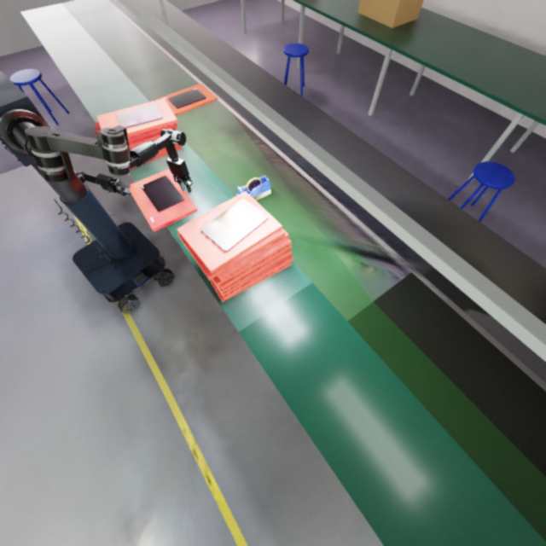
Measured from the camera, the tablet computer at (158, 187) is 1.67 m away.
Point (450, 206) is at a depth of 1.64 m.
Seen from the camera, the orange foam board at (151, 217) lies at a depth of 1.56 m.
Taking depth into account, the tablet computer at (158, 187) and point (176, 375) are 1.23 m apart.
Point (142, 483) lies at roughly 1.58 m from the camera.
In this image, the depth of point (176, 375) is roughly 1.87 m.
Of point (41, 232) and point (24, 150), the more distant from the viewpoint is point (41, 232).
